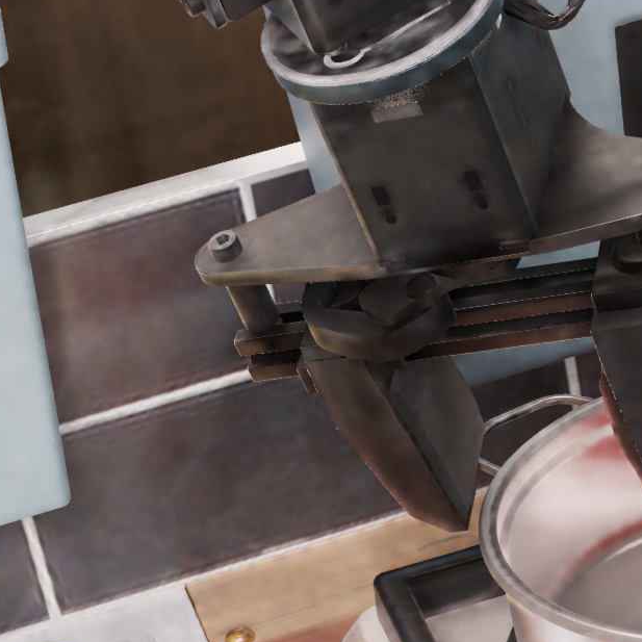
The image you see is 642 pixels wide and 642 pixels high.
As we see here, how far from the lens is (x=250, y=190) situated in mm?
540

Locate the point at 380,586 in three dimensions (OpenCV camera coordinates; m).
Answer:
(0.013, 0.056, 0.520)

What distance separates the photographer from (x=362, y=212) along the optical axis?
16.17 inches

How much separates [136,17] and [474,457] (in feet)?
0.80

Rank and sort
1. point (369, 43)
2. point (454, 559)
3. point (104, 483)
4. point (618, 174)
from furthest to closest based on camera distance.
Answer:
point (104, 483)
point (454, 559)
point (618, 174)
point (369, 43)

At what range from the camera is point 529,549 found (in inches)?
18.65

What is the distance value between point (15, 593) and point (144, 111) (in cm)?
16.6

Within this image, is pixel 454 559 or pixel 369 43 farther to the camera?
pixel 454 559

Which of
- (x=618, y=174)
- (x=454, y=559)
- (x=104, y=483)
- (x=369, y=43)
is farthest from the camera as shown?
(x=104, y=483)

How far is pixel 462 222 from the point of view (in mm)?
408

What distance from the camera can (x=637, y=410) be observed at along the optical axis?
0.42m

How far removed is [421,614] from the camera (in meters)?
0.51

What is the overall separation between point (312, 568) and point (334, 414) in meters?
0.14

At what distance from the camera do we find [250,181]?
539mm

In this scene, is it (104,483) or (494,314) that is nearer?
(494,314)

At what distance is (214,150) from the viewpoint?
687mm

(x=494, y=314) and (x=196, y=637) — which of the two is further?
(x=196, y=637)

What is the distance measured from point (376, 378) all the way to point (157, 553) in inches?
6.01

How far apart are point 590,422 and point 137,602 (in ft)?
0.45

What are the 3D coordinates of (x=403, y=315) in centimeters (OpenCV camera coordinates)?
(1.4, -0.1, 41.7)

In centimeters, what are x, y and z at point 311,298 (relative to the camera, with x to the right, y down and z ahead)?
(-0.2, -0.4, 43.2)

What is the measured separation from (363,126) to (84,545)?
0.20m

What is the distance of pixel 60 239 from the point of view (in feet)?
1.75
